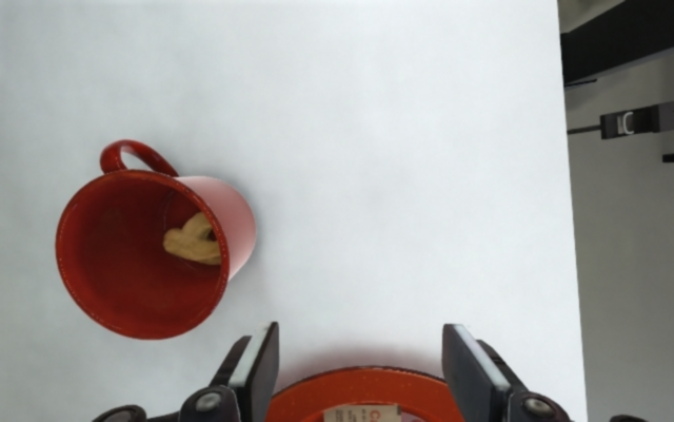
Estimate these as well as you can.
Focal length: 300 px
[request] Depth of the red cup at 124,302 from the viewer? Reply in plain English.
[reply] The estimated depth of the red cup at 124,302 from the camera is 17.6 centimetres.
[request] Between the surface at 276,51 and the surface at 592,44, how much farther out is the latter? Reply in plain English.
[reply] The surface at 592,44 is farther from the camera than the surface at 276,51 by 17.9 centimetres.
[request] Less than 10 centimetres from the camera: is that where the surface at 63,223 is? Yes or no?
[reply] no
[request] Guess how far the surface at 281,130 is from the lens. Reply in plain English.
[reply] In camera coordinates, the surface at 281,130 has a depth of 22.1 centimetres.
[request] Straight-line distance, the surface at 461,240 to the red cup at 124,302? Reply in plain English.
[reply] The Euclidean distance from the surface at 461,240 to the red cup at 124,302 measures 22.7 centimetres.
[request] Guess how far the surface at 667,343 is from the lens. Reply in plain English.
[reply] The estimated depth of the surface at 667,343 from the camera is 118.1 centimetres.
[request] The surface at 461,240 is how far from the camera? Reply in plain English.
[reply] The distance from the camera to the surface at 461,240 comes out to 22.9 centimetres.
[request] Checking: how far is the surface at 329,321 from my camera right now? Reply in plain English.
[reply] The estimated depth of the surface at 329,321 from the camera is 24.3 centimetres.
